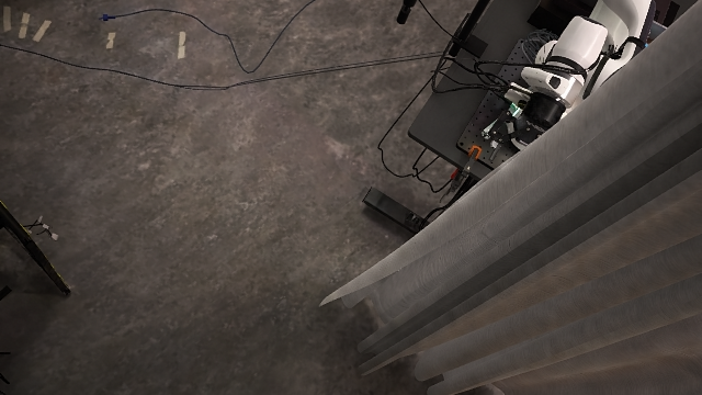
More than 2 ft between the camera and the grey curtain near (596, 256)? Yes
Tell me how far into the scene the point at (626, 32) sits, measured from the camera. 6.1 ft
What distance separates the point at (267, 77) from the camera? 10.1 ft
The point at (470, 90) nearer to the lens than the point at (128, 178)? Yes
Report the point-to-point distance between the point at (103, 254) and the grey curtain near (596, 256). 6.3 ft
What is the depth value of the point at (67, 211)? 8.9 ft
